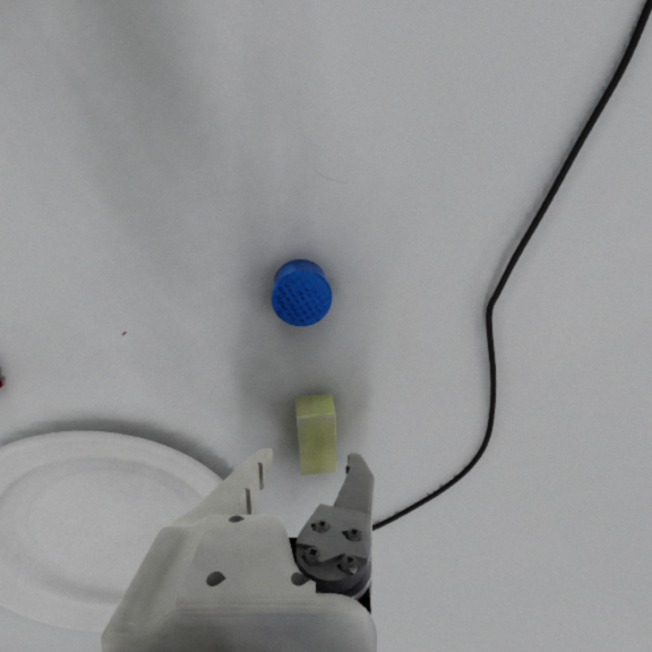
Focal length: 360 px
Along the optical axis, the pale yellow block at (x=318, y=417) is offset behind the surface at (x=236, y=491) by 0.045 meters.
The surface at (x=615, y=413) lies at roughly 0.231 meters from the camera.
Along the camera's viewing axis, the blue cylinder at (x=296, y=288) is 0.153 meters out.
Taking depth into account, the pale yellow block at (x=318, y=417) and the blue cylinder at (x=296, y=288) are 0.071 meters apart.
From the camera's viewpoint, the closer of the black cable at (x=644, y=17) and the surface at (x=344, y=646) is the surface at (x=344, y=646).
